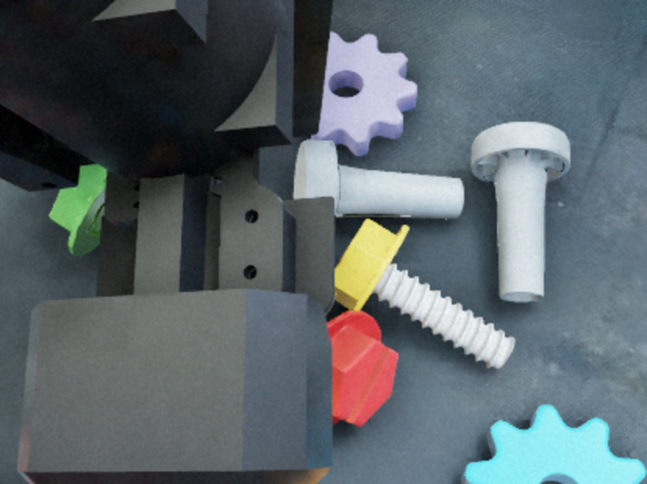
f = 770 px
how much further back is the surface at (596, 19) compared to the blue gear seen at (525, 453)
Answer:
9.6 centimeters
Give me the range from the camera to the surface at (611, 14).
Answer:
31.6 centimeters
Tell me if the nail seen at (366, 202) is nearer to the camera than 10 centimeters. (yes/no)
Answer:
no
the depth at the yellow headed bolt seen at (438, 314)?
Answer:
23.5 centimeters
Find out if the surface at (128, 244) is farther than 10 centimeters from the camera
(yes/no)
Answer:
yes
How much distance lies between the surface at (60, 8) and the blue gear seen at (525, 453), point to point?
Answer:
17.2 centimeters
